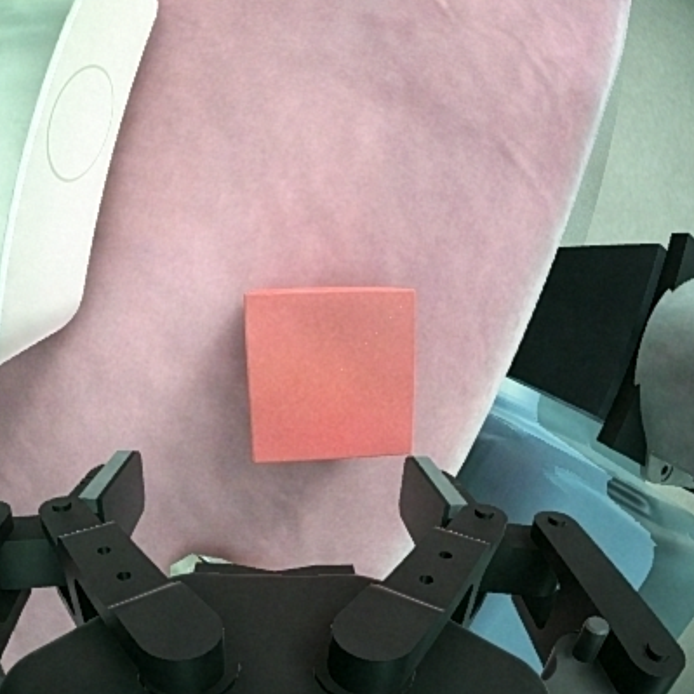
How wide is the red block, for grasping purposes?
7.2cm
How far from the camera would you say the red block is?
18.6cm
